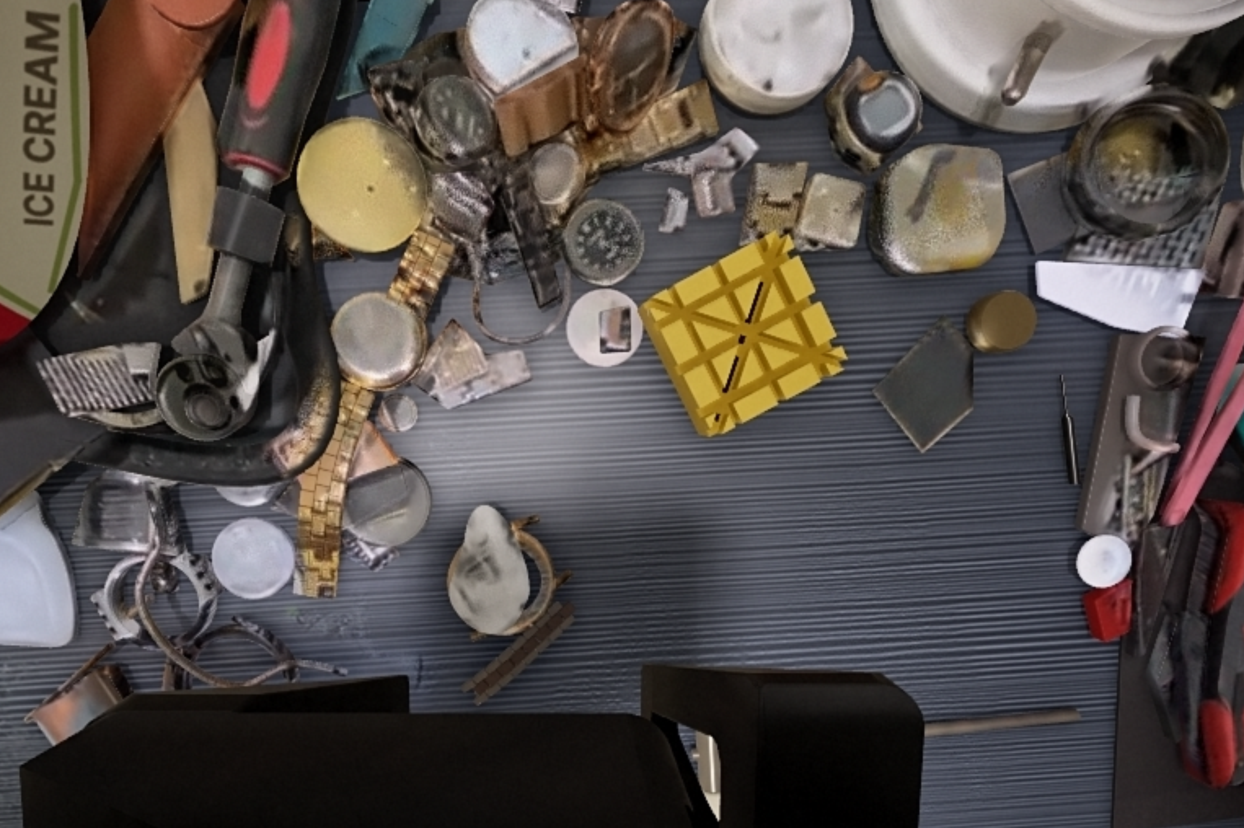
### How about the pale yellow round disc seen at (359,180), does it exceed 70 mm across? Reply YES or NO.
NO.

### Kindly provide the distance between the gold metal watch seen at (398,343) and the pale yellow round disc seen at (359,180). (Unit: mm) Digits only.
52

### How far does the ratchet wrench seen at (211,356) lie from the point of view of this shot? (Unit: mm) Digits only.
191

